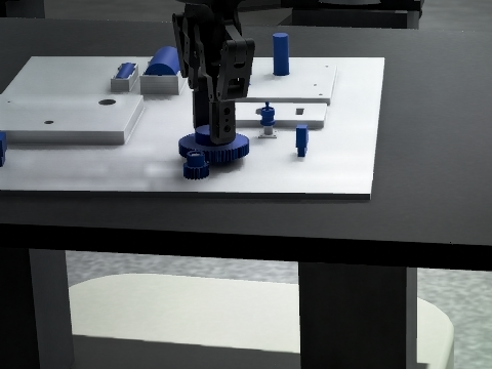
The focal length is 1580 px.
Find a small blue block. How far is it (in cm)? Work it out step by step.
Position in the image: (300, 136)
Edges: (301, 125), (301, 156)
Size in the image = 156 - 125 = 31 px
True size: about 2.9 cm
Depth = focal length * true size / size in the image = 1580 * 2.9 / 31 = 147.8 cm
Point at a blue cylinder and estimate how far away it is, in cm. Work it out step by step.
Position in the image: (281, 45)
Edges: (280, 32), (280, 75)
Size in the image = 75 - 32 = 43 px
True size: about 4.4 cm
Depth = focal length * true size / size in the image = 1580 * 4.4 / 43 = 161.7 cm
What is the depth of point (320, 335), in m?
2.062
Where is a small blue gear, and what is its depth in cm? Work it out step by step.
Position in the image: (194, 168)
Edges: (196, 150), (196, 179)
Size in the image = 179 - 150 = 29 px
True size: about 2.6 cm
Depth = focal length * true size / size in the image = 1580 * 2.6 / 29 = 141.7 cm
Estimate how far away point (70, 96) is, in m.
1.543
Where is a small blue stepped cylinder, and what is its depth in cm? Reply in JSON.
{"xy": [267, 111], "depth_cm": 145.6}
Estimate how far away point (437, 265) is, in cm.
126.7
